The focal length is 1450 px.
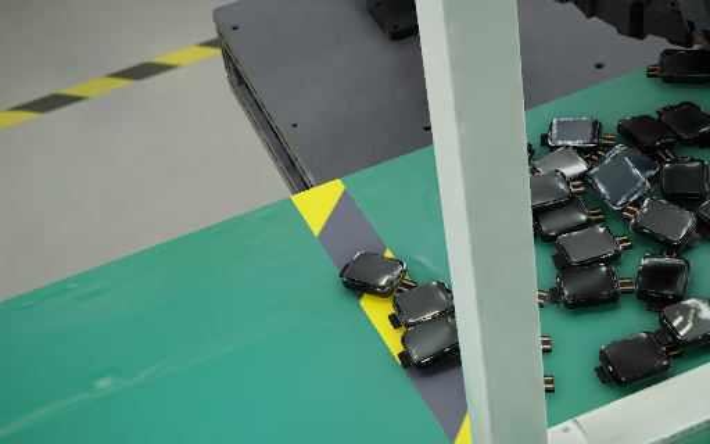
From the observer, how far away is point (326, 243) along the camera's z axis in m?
1.084

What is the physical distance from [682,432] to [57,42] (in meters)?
2.010

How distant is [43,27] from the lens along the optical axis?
2.756 meters

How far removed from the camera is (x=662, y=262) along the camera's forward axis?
1.006m

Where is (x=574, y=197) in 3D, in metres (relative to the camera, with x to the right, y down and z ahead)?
(0.160, -0.018, 1.058)

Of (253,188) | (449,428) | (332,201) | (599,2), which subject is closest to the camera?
(449,428)

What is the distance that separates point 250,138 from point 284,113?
641 mm

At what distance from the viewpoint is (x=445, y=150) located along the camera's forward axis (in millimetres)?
719

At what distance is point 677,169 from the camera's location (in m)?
1.076

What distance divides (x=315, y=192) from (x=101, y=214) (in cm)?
125.3

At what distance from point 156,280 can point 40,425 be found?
0.147m

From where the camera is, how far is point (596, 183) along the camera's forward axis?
1.063m

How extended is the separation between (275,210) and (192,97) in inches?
56.55

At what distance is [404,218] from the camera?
1093 mm

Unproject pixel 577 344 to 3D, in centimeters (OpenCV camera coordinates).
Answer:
(15.0, 8.3, 97.7)

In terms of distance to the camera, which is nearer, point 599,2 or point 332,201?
point 332,201

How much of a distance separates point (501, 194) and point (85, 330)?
43.2 centimetres

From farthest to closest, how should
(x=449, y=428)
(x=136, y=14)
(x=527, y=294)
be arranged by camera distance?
(x=136, y=14), (x=449, y=428), (x=527, y=294)

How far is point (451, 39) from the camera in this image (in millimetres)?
654

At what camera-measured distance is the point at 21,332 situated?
41.69 inches

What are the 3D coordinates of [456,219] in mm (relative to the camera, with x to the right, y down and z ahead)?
(52, -1, 745)

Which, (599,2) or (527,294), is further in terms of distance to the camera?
(599,2)

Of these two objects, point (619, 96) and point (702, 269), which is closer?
point (702, 269)
